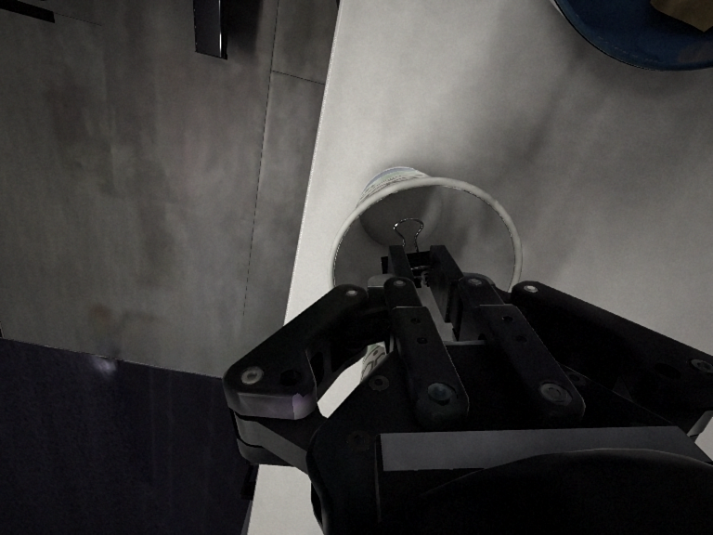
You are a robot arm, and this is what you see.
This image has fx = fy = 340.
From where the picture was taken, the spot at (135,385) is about 149 centimeters away.
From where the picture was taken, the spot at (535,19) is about 21 centimeters away.
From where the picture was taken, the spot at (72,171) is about 109 centimeters away.
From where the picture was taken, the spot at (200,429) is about 161 centimeters away.
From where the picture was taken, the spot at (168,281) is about 126 centimeters away.
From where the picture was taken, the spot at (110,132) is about 104 centimeters away.
